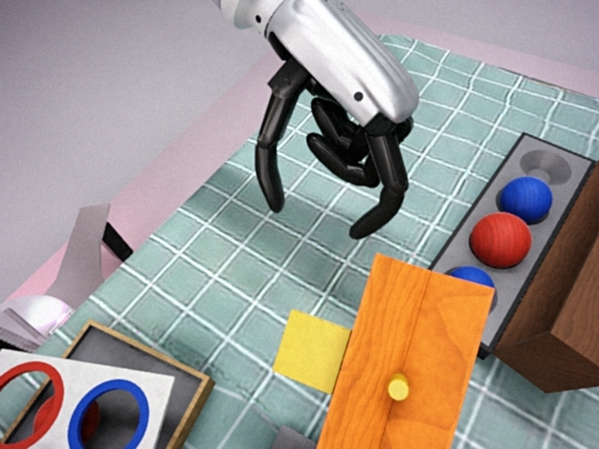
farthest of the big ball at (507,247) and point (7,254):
point (7,254)
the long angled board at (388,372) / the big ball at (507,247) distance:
183 mm
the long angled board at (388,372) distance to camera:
192 mm
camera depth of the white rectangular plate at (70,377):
268 mm
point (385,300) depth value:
192 mm
